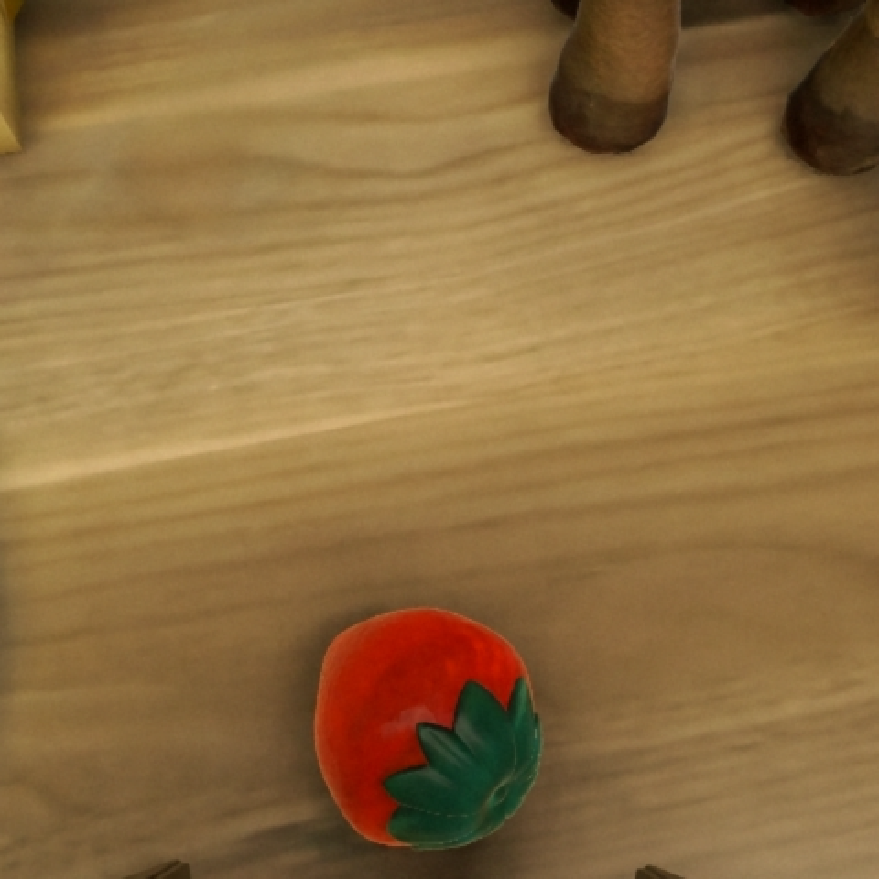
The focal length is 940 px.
the red strawberry toy how wide
(in cm)
The red strawberry toy: about 4.2 cm.
Give me the range from the camera to the red strawberry toy. (in cm)
I'd estimate 16.7 cm.
Please tell me the depth of the brown toy moose located at (863, 107) as seen from the camera. (in cm)
Looks like 24.6 cm.
